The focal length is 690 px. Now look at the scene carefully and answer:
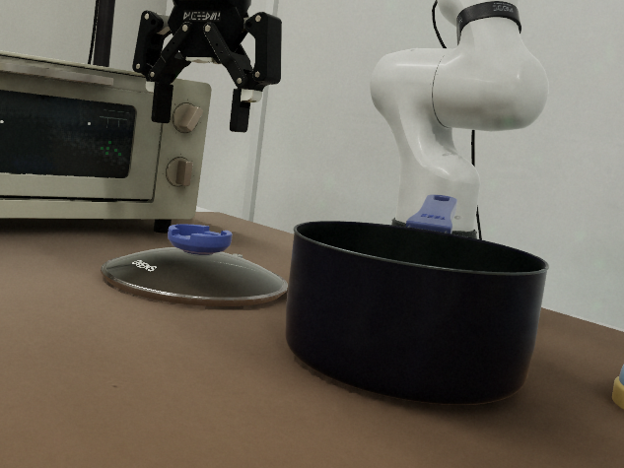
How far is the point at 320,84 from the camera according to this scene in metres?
1.910

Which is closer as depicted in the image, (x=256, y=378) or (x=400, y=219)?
(x=256, y=378)

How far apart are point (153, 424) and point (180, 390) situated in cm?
4.6

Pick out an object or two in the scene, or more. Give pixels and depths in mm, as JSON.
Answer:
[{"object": "glass pot lid", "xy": [238, 277], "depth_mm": 595}, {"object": "dark saucepan", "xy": [435, 323], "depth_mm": 399}]

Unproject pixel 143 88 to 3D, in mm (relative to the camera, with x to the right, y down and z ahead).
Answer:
(-199, -172, 786)

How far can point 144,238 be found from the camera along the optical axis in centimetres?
81.6

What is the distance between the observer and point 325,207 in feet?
6.243

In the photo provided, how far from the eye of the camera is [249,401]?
0.383m

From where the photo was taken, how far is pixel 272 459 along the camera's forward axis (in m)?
0.322

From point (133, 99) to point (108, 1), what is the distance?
2.348 feet

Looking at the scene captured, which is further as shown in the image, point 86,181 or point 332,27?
point 332,27

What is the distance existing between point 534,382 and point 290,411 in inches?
7.63

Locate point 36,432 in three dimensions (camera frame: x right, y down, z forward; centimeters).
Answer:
(-12.6, 9.1, 31.4)

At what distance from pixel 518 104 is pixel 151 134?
45.7cm

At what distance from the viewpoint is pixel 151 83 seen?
0.636 metres

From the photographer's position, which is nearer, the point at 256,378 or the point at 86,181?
the point at 256,378

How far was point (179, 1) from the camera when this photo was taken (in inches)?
24.00

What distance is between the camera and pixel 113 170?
78.9 cm
